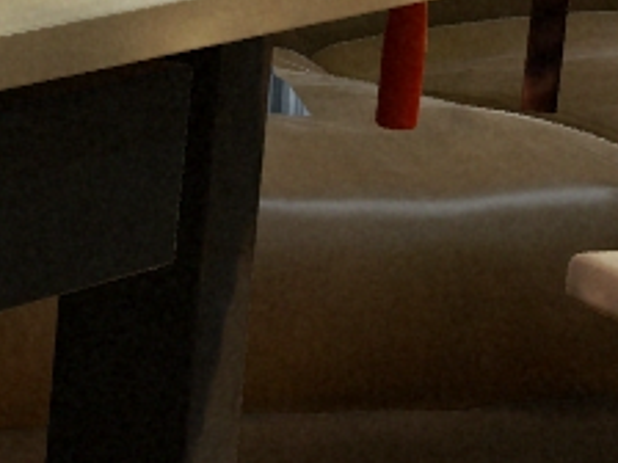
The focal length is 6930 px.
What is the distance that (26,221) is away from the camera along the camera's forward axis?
3.026m

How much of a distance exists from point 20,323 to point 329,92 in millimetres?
410

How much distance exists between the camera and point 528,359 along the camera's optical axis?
4.236m

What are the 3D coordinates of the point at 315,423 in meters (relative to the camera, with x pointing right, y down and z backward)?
(0.004, 0.115, -4.171)

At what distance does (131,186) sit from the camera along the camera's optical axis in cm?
310.4

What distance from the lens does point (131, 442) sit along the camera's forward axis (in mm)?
3588

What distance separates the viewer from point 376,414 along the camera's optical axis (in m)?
4.192

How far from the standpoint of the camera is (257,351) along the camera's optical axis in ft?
13.560

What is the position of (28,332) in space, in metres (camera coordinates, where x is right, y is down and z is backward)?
(-0.164, 0.059, -4.047)

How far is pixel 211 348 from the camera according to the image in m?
3.579

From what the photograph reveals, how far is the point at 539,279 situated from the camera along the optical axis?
4225mm

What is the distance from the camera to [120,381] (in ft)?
11.765

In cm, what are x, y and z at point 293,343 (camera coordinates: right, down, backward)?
(-0.9, 6.7, -414.4)
